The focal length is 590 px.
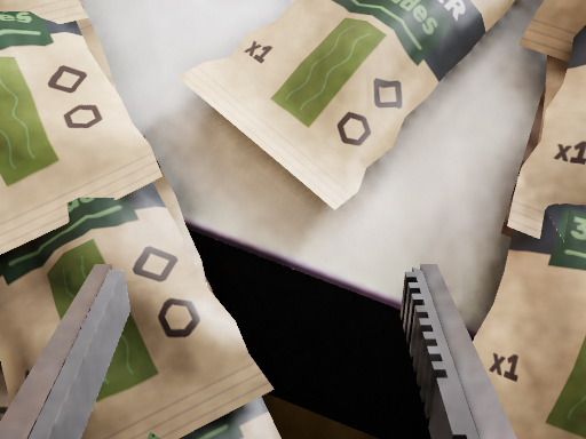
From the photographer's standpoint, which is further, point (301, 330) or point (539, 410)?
point (301, 330)

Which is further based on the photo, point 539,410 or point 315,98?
point 315,98

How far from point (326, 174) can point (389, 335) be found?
0.053 meters

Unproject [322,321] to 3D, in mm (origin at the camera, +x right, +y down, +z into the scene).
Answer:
(9, 32, 183)

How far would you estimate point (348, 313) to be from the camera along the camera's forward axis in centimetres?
18.3

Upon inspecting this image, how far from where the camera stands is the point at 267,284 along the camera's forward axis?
0.186 metres

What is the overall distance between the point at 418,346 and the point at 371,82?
102mm

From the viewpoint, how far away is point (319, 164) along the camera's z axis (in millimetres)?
185

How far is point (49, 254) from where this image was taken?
0.160m

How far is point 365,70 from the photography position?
188 millimetres

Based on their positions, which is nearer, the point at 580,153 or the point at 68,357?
the point at 68,357

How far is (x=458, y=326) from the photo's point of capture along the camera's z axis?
11.2 centimetres

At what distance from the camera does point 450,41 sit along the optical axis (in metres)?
0.197

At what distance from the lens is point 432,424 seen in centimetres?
10.4

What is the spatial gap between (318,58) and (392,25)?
0.083 feet

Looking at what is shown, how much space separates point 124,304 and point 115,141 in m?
0.057

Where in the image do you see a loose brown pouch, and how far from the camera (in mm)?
(330,112), 187 mm

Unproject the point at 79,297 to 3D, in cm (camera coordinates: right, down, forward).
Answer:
(-4.3, 1.6, 12.0)
